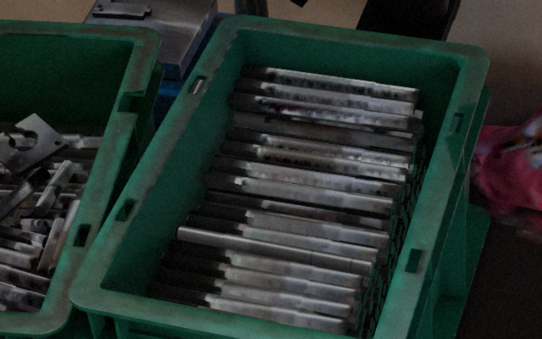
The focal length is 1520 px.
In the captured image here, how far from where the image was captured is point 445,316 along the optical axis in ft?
3.61

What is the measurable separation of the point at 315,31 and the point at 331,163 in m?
0.11

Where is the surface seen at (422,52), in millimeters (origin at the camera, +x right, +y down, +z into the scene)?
(110, -85, 1100)

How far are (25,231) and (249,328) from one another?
21.9cm

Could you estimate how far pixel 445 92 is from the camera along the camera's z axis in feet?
3.65

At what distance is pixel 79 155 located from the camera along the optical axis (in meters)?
1.17

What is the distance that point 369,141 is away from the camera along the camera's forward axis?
1097 mm

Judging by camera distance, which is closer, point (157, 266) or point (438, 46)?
point (157, 266)

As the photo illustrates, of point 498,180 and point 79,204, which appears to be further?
point 498,180

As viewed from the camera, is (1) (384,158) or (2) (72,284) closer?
(2) (72,284)

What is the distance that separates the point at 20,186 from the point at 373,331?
0.28 m

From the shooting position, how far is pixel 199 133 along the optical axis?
1.08 meters

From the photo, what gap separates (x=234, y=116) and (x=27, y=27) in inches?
6.89

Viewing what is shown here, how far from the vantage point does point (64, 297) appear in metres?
0.94

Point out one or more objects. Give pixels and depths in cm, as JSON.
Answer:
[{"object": "metal rod", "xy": [329, 262], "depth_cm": 101.1}, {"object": "shaft", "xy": [267, 279], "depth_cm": 101.2}]

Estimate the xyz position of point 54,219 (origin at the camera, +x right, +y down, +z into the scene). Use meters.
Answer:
(-0.156, 0.036, 1.092)

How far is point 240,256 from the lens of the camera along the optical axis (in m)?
1.03

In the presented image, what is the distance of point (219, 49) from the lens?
1.12 meters
